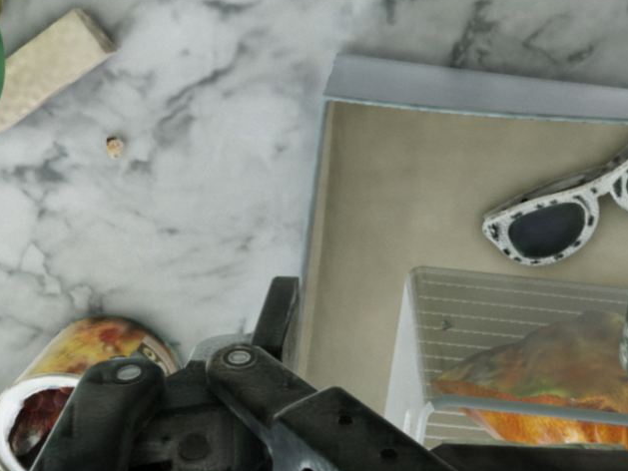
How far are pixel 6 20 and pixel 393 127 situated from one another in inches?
7.96

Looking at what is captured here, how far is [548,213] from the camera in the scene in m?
0.297

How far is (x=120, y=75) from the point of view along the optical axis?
1.004 feet

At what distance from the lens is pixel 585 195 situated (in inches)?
11.33

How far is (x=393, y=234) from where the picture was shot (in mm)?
326

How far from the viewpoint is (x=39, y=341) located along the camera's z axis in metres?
0.372

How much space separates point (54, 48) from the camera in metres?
0.288

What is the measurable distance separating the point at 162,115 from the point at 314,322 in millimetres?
145

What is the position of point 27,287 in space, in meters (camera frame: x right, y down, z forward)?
(-0.167, 0.030, 0.358)

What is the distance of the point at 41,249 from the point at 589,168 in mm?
308

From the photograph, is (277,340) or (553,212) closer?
(277,340)

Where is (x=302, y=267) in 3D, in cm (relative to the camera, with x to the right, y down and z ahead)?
(-0.4, 1.1, 20.9)

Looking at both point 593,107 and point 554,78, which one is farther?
point 554,78

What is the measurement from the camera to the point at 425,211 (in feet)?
1.049

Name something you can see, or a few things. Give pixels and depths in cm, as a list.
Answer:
- wooden block [75,54]: 28.9 cm

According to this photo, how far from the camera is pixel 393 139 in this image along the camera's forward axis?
0.306 m

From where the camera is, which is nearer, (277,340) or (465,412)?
(277,340)

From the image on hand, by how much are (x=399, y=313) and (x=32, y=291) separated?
21.6 centimetres
